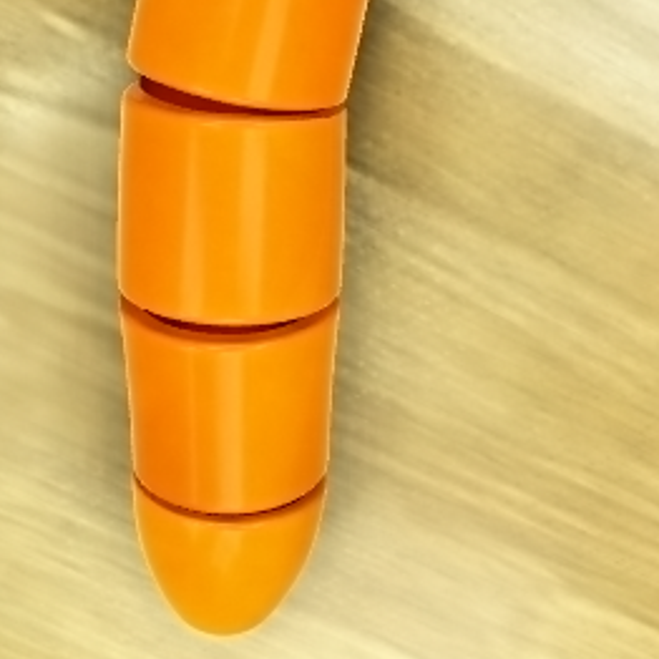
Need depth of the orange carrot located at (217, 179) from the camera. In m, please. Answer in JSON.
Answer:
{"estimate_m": 0.194}
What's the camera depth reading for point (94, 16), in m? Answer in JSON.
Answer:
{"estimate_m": 0.217}
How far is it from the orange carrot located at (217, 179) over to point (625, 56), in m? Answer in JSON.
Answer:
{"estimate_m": 0.074}
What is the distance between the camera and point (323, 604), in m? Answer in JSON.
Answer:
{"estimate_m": 0.264}
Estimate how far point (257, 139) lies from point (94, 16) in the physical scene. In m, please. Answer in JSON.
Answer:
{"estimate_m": 0.044}
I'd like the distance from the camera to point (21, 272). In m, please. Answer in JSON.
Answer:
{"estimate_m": 0.235}
